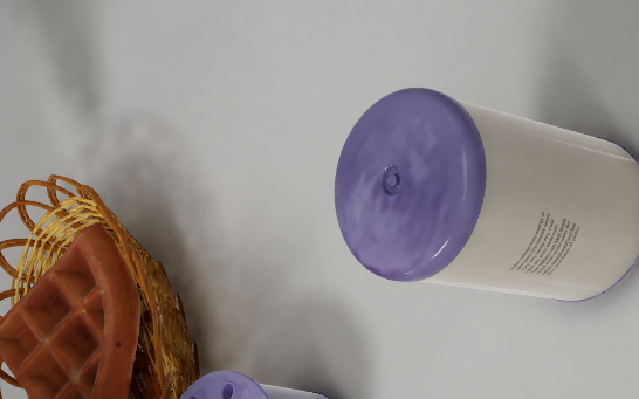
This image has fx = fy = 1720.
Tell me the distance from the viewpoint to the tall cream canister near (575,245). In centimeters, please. about 60.8 cm
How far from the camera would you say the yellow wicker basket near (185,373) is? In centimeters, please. about 78.6 cm
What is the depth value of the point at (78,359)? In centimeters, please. about 81.0 cm
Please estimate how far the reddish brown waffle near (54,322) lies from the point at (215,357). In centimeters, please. about 8.0 cm
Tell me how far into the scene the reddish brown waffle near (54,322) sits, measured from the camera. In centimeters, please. about 82.0 cm
